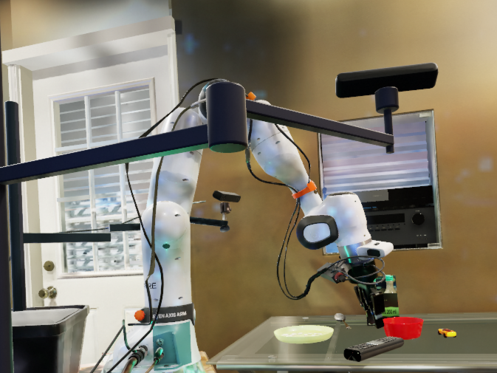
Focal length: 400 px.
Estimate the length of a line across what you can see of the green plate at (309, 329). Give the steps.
Actual span ≈ 17.1 cm
Edge pixels: (274, 334), (332, 334)
Span in the image = 332 - 274 = 58 px
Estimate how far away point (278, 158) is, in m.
0.994
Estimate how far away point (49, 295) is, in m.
2.023
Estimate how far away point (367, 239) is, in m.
0.986
